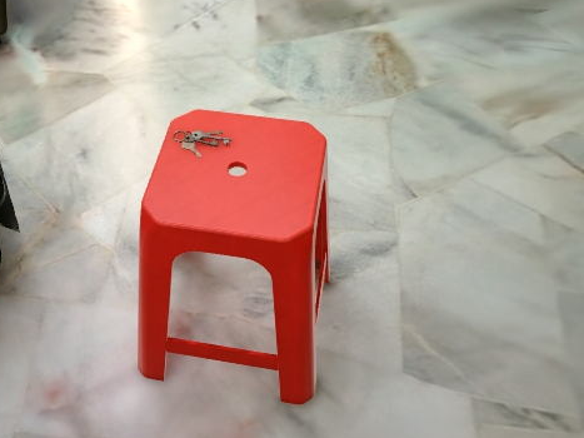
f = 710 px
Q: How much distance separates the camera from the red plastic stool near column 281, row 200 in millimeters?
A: Around 1140 millimeters.
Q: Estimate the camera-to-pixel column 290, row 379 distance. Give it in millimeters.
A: Pixel column 290, row 379 sits about 1339 millimeters away.
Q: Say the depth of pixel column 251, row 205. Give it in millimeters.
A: Depth: 1129 millimeters.
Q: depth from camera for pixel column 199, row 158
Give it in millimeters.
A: The camera is 1193 millimeters from pixel column 199, row 158.
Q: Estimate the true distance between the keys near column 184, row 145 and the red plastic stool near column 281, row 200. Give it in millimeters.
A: roughly 204 millimeters
